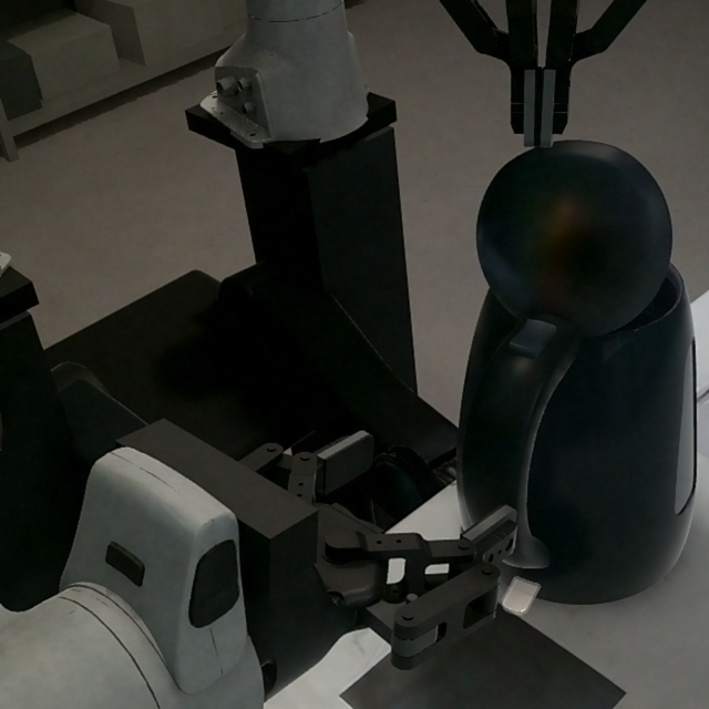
> Please verify whether the lens is less than 60 inches from the kettle at pixel (605, 517). True or false?
True
> Tell me the distance between the kettle at pixel (605, 517) and point (59, 567). Use inches. Reply in plain English.
About 29.7 inches, straight-line.
> Could you estimate how far point (551, 108) is from the camera in inches? Reply in plain English.
Around 20.9 inches.
> Measure the straight-line distance from point (206, 677) to point (534, 332). Use inches. Reply in plain English.
The distance is about 11.4 inches.
> I need the actual distance from point (503, 293) to point (335, 402), not the on-screen one. Use inches. Reply in plain English.
The distance is about 23.6 inches.
